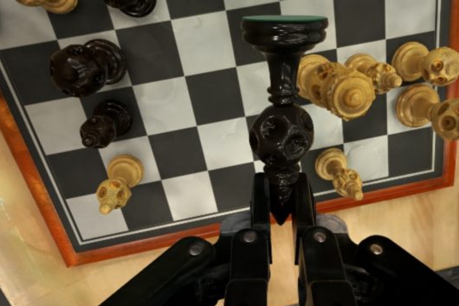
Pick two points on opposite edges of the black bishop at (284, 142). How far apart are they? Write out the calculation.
Real span: about 8.6 cm
Edges: (284, 15), (284, 222)
Span in the image = 222 - 15 = 207 px
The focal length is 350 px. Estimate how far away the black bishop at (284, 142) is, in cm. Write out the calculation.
Distance = focal length * real span / span in the image = 350 * 8.6 / 207 = 14.5 cm
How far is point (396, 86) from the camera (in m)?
0.220
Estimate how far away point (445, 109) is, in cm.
24.4
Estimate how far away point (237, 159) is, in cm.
29.7
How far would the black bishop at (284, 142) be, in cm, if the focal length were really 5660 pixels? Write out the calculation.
Distance = focal length * real span / span in the image = 5660 * 8.6 / 207 = 235.1 cm
